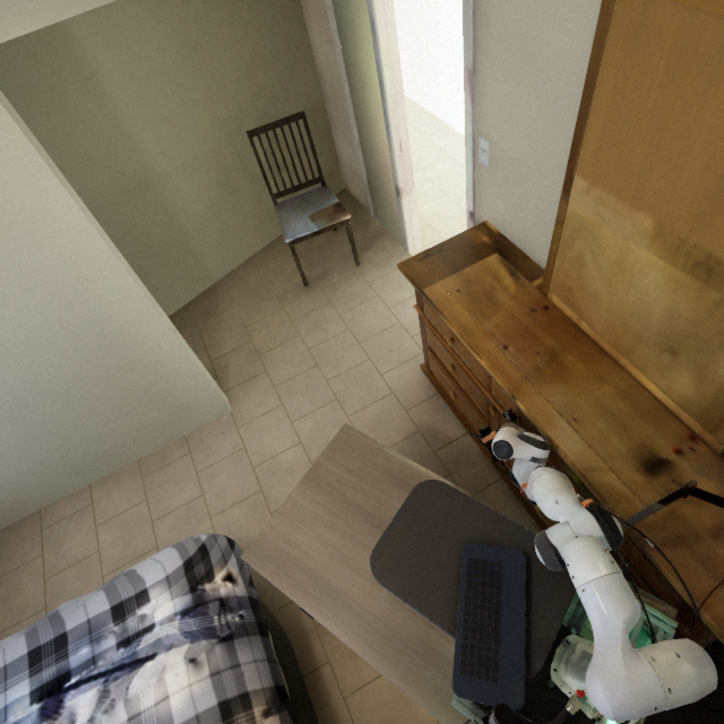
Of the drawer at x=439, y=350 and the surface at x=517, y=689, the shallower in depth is the surface at x=517, y=689.
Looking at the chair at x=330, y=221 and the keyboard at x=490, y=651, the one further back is the chair.
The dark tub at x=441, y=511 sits 149 cm from the camera.
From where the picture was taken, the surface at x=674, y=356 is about 152 cm away.
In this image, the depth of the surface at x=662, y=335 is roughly 153 cm.
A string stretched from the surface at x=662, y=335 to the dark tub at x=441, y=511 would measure 87 cm.
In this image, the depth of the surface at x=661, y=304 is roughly 148 cm.
